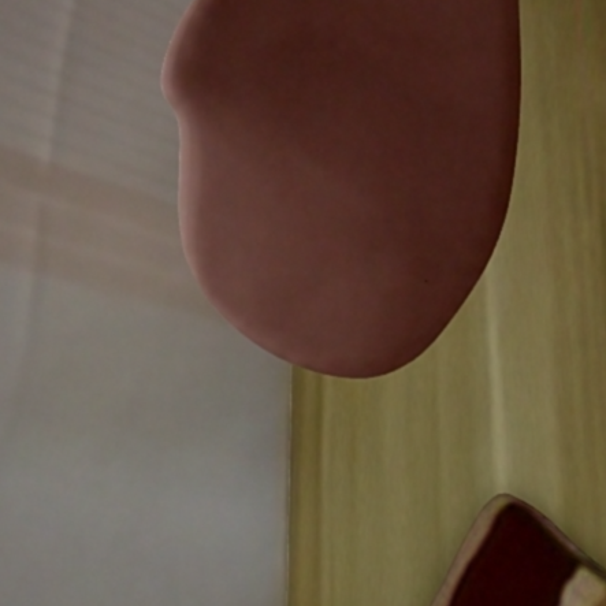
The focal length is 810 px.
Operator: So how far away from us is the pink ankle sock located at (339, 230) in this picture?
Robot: About 13.1 cm.
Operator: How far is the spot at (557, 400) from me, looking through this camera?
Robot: About 26.9 cm.
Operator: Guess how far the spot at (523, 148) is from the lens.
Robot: About 30.5 cm.
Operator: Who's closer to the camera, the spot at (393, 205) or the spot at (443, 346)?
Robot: The spot at (393, 205).
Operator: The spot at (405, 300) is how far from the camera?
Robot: About 13.6 cm.
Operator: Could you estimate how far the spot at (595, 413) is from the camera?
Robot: About 25.6 cm.
